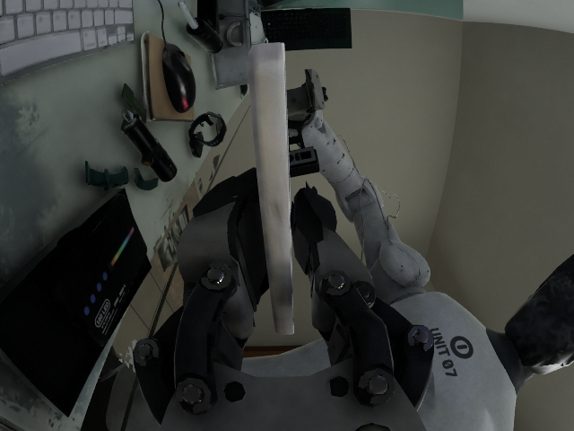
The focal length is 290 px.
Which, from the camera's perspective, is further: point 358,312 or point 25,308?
point 25,308

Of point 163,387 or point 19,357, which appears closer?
point 163,387

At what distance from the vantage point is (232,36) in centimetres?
55.8

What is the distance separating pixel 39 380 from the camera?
0.386ft

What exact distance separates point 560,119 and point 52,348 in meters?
2.091

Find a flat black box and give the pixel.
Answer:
(51, 378)

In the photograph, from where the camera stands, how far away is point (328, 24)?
1013 mm

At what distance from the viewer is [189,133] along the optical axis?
1.490 feet

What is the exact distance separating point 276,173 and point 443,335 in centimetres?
34.6

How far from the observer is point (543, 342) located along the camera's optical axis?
0.286m

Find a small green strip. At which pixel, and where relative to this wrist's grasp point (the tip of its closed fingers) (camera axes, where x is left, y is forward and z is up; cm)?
(134, 105), offset (16.7, 14.5, 11.6)

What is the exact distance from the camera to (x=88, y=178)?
194 mm

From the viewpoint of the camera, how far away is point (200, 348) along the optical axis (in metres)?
0.063

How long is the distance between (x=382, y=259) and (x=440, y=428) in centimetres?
34.1

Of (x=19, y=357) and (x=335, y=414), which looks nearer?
(x=335, y=414)

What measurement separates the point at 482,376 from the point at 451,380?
0.157ft

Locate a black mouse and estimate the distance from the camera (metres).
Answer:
(181, 90), 0.344 metres

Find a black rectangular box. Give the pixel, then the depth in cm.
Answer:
(111, 242), 21.2 cm

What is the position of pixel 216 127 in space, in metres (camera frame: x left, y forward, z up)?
(0.160, 0.619, 0.198)

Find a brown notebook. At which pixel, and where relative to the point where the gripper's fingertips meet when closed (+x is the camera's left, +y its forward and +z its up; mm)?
(161,104), offset (159, 200, 137)

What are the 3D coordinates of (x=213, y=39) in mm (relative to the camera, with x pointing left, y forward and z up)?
(142, 470, 337)

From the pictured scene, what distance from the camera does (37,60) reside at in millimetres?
125
